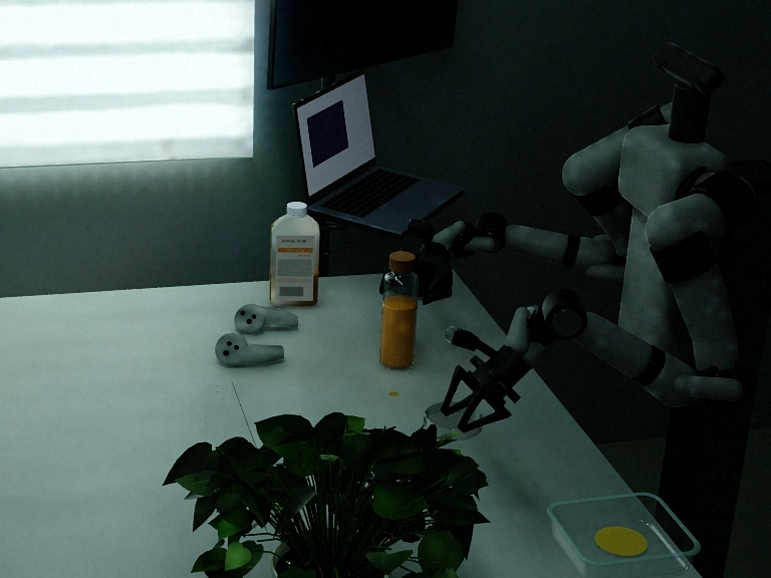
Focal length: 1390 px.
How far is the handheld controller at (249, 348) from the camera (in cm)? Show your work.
Physical size ≈ 13.2 cm
Edge pixels: (215, 348), (283, 348)
Size in the image = 283 − 215 = 68 px
Depth = focal length × physical size / size in the image = 1390 × 13.2 / 68 = 269.8 cm
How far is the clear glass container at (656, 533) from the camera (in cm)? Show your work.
Physical size ≈ 20.7 cm
Edge pixels: (552, 535), (692, 535)
Size in the image = 692 − 552 = 140 px
Depth = focal length × physical size / size in the image = 1390 × 20.7 / 140 = 205.5 cm
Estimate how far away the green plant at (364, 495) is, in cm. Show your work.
Physical size ≈ 39.3 cm
Edge pixels: (186, 495), (478, 495)
Size in the image = 478 − 186 = 292 px
Depth = focal length × physical size / size in the image = 1390 × 39.3 / 292 = 187.1 cm
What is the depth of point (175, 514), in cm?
217.0
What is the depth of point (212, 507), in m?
1.886
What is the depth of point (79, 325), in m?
2.787
